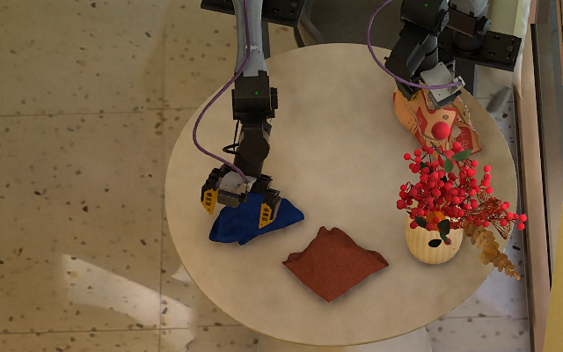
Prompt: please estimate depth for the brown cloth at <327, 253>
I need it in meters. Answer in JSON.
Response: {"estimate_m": 4.39}

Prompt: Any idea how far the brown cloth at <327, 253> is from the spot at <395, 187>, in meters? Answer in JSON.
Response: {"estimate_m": 0.23}

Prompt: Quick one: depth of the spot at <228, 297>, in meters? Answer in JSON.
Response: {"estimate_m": 4.40}

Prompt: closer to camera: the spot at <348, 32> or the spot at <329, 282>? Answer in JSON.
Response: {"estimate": "spot at <329, 282>"}

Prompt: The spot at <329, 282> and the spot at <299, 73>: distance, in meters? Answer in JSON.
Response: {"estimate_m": 0.52}

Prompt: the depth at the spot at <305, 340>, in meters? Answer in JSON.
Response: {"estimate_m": 4.34}

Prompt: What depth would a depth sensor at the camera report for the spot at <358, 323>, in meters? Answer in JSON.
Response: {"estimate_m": 4.36}

